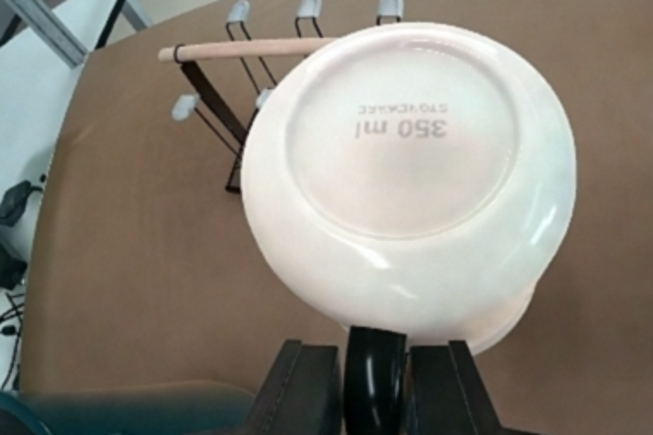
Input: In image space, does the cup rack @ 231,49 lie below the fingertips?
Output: No.
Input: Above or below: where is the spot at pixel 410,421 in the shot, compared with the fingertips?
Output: Below.
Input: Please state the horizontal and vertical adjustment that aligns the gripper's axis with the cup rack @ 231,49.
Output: Left 126 millimetres and up 153 millimetres.
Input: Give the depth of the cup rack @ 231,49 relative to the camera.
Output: 306 millimetres.
